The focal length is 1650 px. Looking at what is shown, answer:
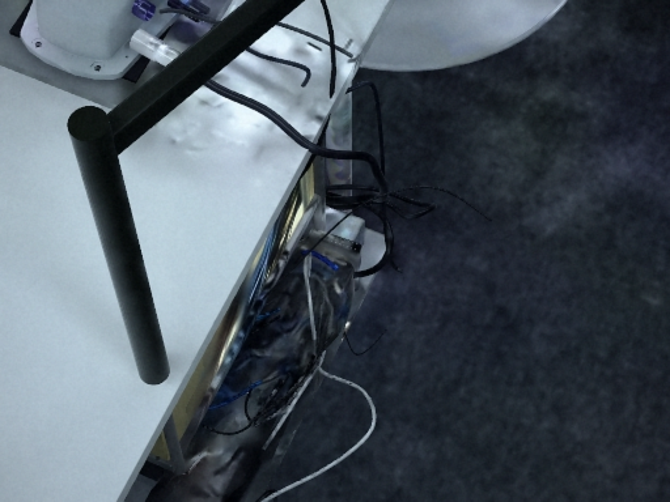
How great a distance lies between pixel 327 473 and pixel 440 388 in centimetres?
22.5

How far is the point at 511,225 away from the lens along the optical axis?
2.73 metres

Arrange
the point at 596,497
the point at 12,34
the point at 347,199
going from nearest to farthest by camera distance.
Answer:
the point at 12,34, the point at 347,199, the point at 596,497

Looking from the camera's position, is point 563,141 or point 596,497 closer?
point 596,497

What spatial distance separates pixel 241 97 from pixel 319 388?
0.80m

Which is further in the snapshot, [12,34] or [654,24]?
[654,24]

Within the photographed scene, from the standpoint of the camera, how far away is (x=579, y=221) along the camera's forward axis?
2.73 m

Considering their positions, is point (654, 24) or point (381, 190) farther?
point (654, 24)

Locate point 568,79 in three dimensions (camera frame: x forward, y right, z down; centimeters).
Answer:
(286.1, 40.5, -29.8)

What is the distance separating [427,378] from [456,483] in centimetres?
17.8

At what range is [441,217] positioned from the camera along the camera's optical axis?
107.56 inches

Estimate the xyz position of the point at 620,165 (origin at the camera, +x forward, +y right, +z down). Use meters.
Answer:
(2.778, 0.481, -0.144)

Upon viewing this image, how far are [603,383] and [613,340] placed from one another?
77 mm

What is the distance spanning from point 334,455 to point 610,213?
62.4cm

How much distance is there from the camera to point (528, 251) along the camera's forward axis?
2.70 m

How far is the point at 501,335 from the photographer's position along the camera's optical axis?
2.63m

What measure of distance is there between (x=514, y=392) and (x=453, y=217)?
32.5cm

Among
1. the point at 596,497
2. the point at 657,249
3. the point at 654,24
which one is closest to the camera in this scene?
the point at 596,497

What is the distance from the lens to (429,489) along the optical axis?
8.244 ft

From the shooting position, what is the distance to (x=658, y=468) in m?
2.53

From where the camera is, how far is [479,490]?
2.51m

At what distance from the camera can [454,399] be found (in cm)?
258.1

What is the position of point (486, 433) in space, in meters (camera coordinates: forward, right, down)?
(2.555, 0.234, 0.282)
